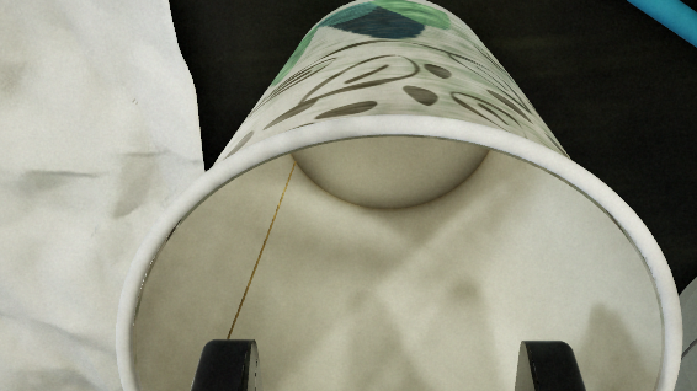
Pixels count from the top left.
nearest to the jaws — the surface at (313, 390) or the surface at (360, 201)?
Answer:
the surface at (313, 390)
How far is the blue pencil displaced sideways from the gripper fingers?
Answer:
right 71 mm
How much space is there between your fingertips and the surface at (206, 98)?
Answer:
131 mm
